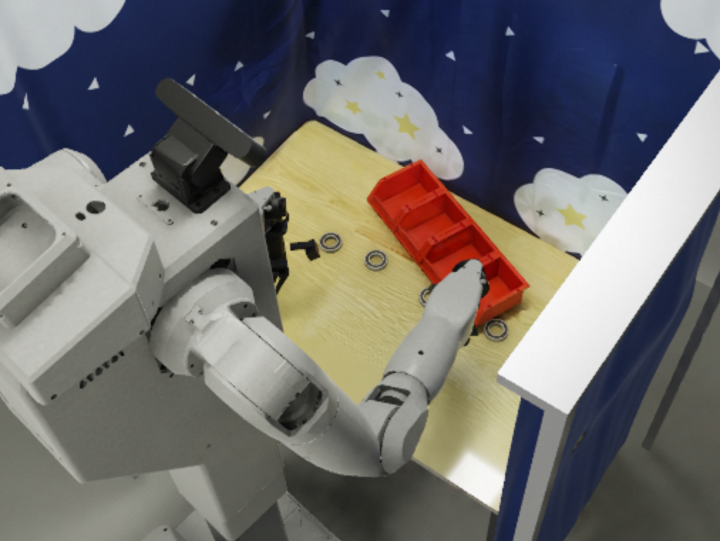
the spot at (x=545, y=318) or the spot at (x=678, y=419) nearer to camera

The spot at (x=545, y=318)

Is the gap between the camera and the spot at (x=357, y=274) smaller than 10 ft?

Yes

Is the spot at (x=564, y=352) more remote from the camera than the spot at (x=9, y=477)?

No

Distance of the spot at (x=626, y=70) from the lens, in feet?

6.0 ft

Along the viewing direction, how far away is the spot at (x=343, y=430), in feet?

4.7 ft

